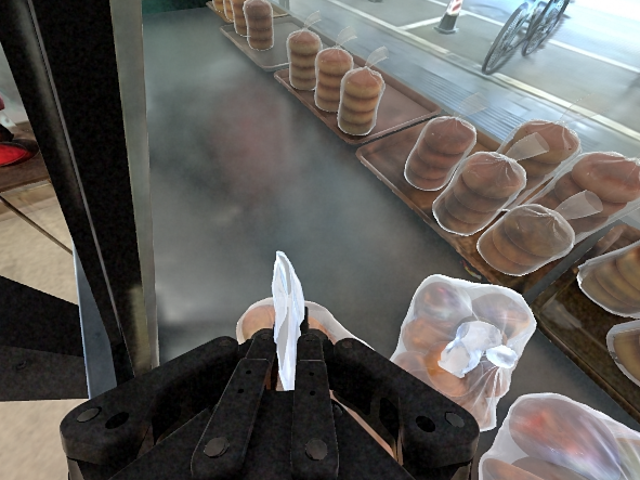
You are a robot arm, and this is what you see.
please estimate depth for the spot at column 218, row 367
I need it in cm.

10.2 centimetres

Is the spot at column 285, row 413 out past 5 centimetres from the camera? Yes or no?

Yes

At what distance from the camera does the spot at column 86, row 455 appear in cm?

6.2 centimetres

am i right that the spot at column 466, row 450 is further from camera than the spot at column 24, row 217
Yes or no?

No

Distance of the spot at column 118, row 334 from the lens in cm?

25.5 centimetres

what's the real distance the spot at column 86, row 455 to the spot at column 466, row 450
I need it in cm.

10.9 centimetres

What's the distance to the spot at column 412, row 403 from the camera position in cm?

7.8 centimetres

